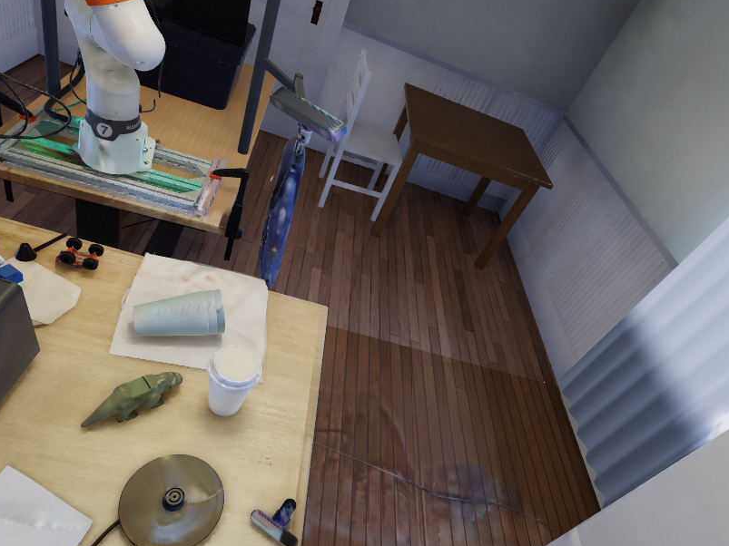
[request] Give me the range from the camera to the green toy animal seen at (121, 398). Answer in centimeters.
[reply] 76.1 centimetres.
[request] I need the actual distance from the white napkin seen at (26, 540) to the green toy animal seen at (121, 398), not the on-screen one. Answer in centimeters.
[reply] Just about 20.9 centimetres.
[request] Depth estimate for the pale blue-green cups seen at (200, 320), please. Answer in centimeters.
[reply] Close to 90.6 centimetres.
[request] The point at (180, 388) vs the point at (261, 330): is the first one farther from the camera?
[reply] No
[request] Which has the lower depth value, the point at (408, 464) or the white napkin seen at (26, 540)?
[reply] Looks like the white napkin seen at (26, 540).
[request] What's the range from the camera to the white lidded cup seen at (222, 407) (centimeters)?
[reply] The white lidded cup seen at (222, 407) sits about 82.9 centimetres away.
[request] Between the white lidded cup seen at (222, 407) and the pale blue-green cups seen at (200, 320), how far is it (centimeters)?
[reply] That's roughly 17.5 centimetres.
